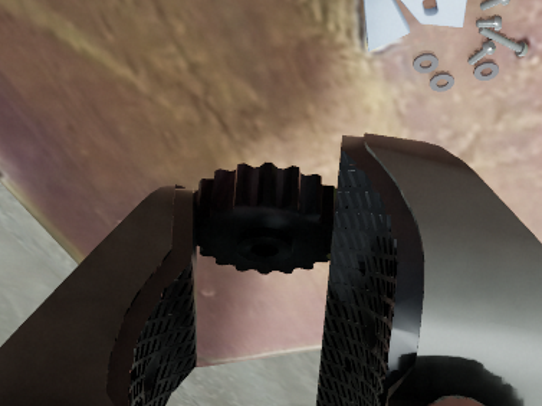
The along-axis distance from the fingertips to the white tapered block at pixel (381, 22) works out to 0.15 meters.
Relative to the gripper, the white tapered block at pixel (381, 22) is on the right.
